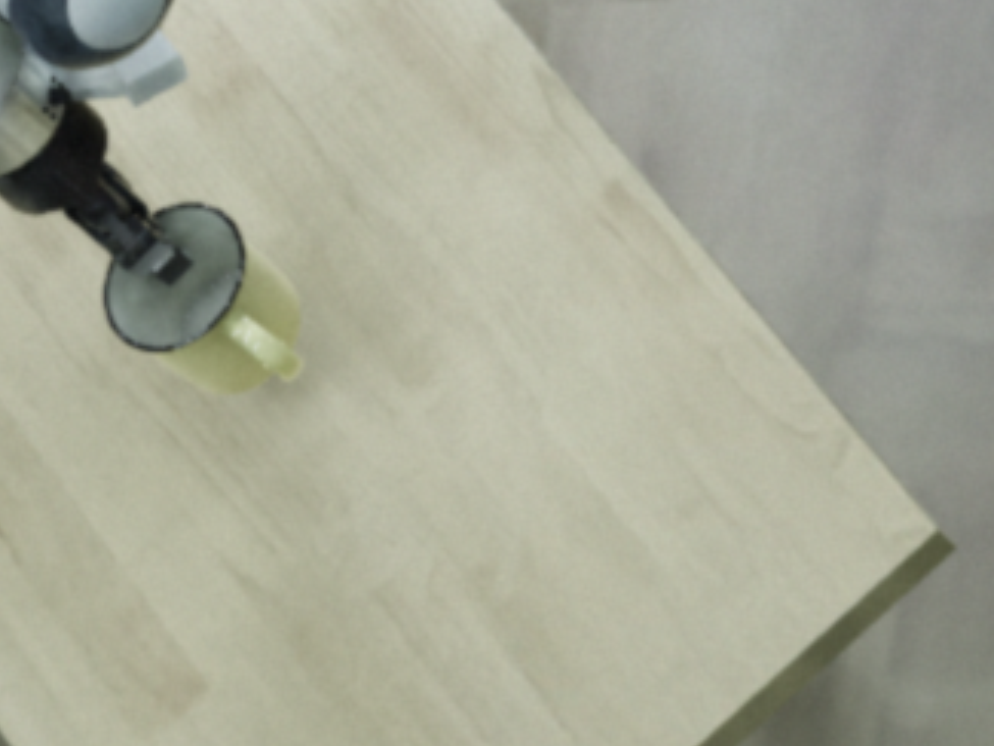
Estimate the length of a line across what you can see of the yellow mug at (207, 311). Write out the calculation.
Physical size: about 8.6 cm
Opposite edges: (159, 360), (262, 257)
Size in the image = sqrt((262 - 159)^2 + (360 - 257)^2) = 146 px
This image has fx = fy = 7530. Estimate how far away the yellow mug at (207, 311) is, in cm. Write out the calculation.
Distance from the camera = focal length * physical size / size in the image = 7530 * 8.6 / 146 = 443.5 cm
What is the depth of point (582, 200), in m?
4.501
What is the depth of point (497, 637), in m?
4.399
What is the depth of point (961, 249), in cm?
520.2
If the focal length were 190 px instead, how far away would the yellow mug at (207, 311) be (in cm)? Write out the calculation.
Distance from the camera = focal length * physical size / size in the image = 190 * 8.6 / 146 = 11.2 cm
